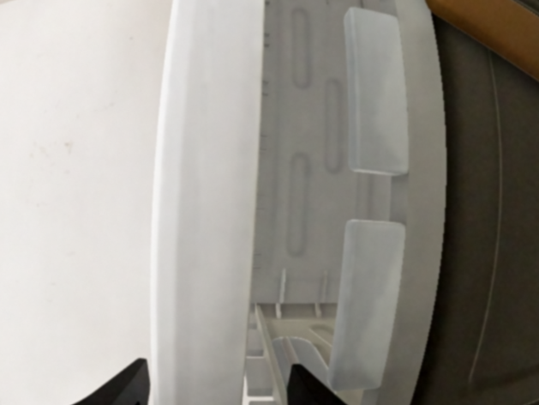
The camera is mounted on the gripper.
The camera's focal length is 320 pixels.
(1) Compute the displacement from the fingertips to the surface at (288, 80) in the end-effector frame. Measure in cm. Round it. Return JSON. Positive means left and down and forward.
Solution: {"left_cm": -8, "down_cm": -14, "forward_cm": 34}
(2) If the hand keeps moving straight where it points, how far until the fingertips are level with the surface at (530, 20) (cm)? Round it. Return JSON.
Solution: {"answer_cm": 2}
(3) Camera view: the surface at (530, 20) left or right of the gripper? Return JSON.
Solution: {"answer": "right"}
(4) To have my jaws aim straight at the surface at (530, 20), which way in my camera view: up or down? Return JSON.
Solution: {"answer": "up"}
